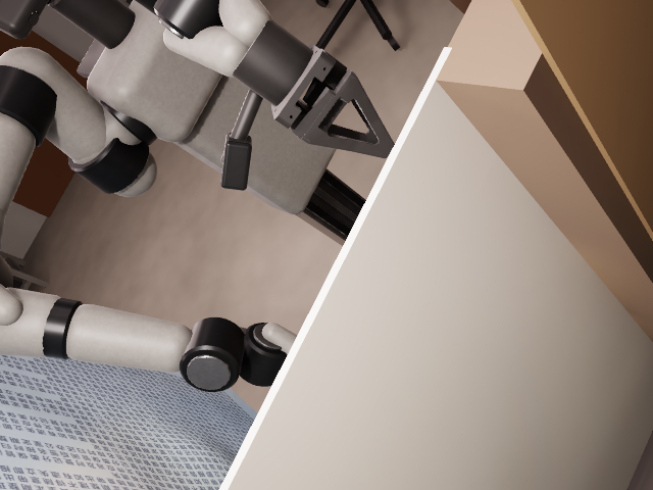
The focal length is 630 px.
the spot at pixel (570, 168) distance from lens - 340 mm.
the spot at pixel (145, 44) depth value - 801 mm.
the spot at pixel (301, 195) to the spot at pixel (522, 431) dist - 650 mm.
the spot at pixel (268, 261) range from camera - 2413 mm.
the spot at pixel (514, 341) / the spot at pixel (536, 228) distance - 84 mm.
